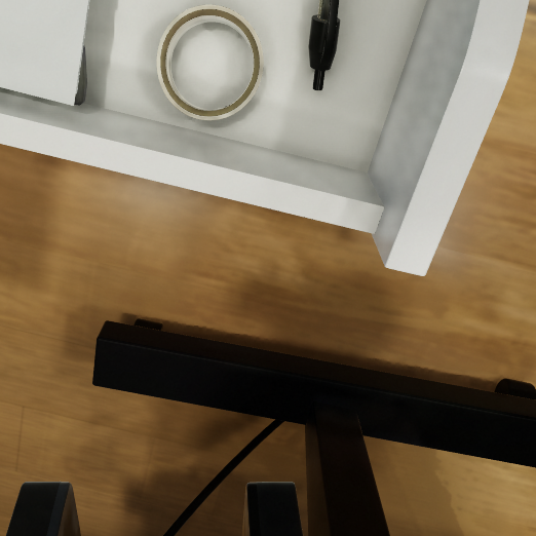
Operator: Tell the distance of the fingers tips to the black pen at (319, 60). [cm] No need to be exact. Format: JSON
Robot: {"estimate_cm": 26}
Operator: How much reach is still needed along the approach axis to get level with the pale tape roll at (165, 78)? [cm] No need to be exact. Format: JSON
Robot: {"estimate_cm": 24}
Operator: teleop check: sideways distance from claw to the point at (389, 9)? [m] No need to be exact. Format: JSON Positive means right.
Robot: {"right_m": 0.09}
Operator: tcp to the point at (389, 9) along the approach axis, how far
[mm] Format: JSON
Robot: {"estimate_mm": 256}
